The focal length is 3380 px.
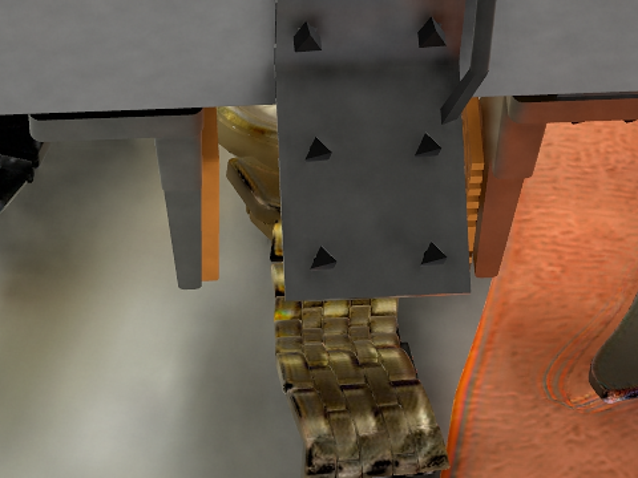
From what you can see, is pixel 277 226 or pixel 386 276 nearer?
pixel 386 276

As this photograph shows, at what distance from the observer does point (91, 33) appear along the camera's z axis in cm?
48.7

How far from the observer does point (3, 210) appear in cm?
61.3

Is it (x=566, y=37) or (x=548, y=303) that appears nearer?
(x=566, y=37)

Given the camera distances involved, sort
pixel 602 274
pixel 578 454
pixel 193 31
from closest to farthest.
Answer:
pixel 193 31 → pixel 578 454 → pixel 602 274

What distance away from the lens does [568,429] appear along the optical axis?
576 millimetres

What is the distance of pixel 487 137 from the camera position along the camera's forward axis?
555mm

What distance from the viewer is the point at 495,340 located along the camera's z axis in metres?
0.595

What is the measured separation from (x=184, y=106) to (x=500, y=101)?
2.24 inches

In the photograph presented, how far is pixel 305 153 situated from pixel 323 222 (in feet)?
0.034

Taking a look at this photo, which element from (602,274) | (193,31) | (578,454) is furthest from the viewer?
(602,274)

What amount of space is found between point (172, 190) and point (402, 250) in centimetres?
6.6

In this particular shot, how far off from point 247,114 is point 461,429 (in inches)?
2.86

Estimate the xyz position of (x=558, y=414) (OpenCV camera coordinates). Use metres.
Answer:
(0.041, 0.030, 0.578)

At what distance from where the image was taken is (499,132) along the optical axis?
21.19 inches

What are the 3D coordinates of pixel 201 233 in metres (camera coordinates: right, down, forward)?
(-0.020, -0.001, 0.566)

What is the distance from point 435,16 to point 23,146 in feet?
0.495

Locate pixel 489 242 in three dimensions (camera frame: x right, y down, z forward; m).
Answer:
(0.029, 0.001, 0.575)

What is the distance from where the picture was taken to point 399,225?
491 millimetres

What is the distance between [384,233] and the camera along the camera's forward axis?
0.491 m

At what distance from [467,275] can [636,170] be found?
0.487 feet

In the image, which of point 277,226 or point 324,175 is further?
point 277,226

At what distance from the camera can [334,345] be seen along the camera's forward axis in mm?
567
